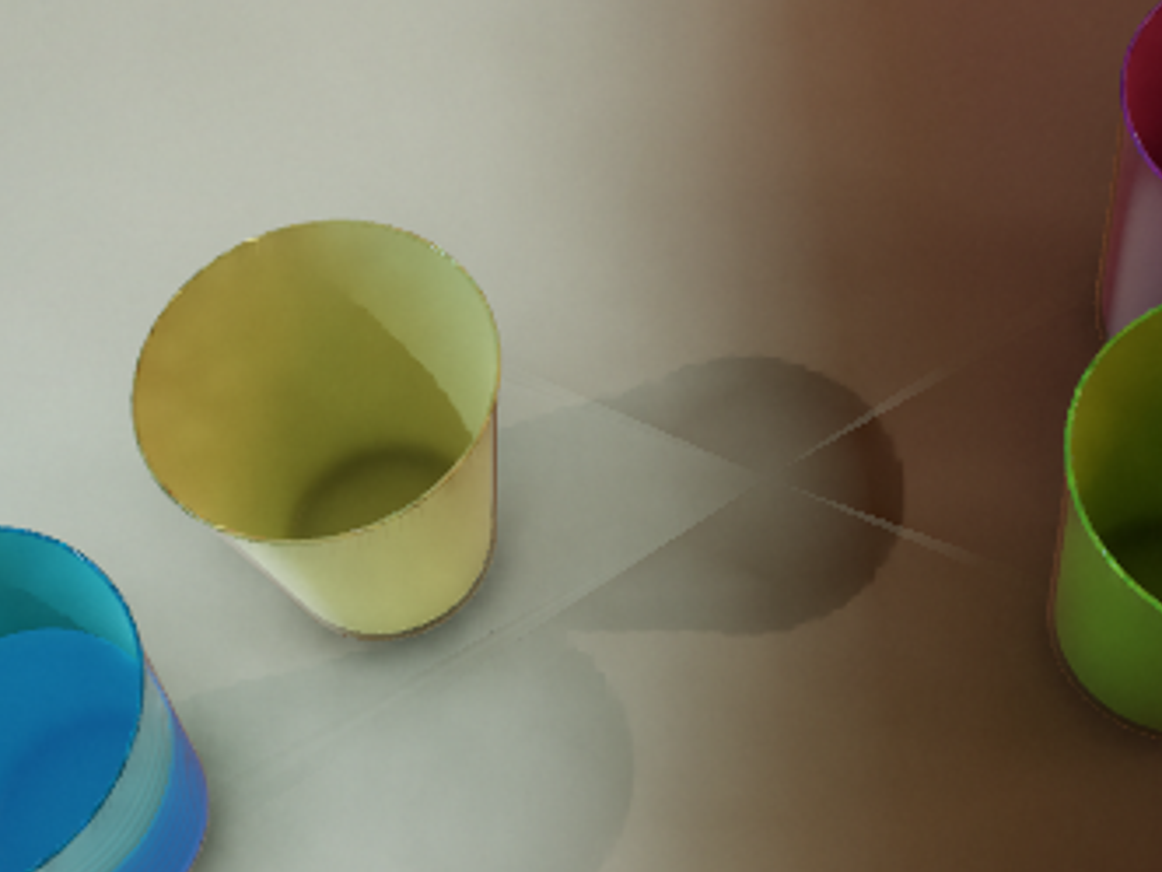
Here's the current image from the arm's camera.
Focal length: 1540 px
The real width of the yellow cup at [285, 397] is roughly 7.6 cm.
Seen from the camera, the blue cup at [61, 744] lies at a depth of 32.7 cm.
